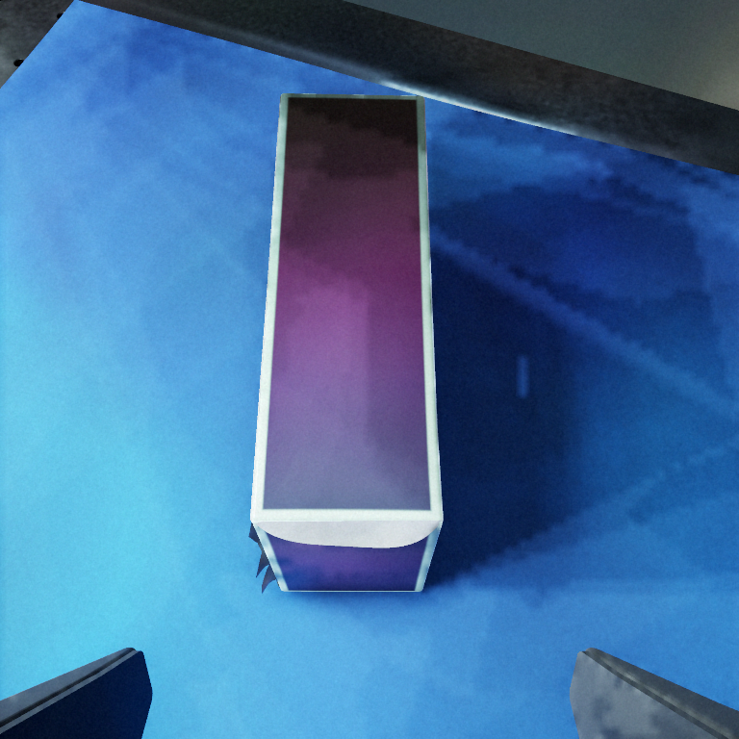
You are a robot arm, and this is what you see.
Distance (pixel (245, 472), the purple box near (365, 475))	74 millimetres.
pixel (558, 311) / pixel (659, 348) distance	33 millimetres.
the purple box near (365, 475) distance from viewpoint	150 millimetres.
deeper object, pixel (245, 472) vs pixel (420, 201)	Pixel (245, 472).
pixel (617, 466) z distance from camera	216 millimetres.
pixel (659, 348) depth	235 millimetres.
straight-line distance pixel (438, 84) to pixel (420, 201)	131 millimetres.
distance from camera to pixel (438, 84)	293 millimetres.
